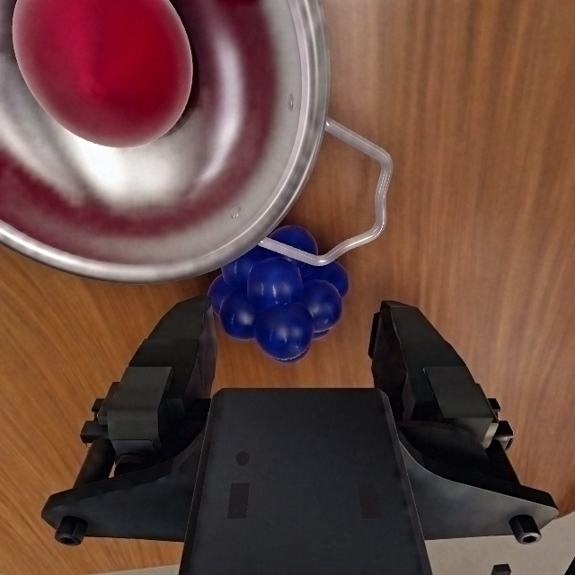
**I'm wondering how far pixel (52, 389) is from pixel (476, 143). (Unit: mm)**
192

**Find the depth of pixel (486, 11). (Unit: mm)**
108

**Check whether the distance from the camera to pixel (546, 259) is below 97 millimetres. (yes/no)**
No

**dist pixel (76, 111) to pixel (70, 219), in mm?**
41

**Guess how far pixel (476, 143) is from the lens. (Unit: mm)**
127

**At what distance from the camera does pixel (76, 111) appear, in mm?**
86

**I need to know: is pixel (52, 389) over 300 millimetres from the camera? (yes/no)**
No

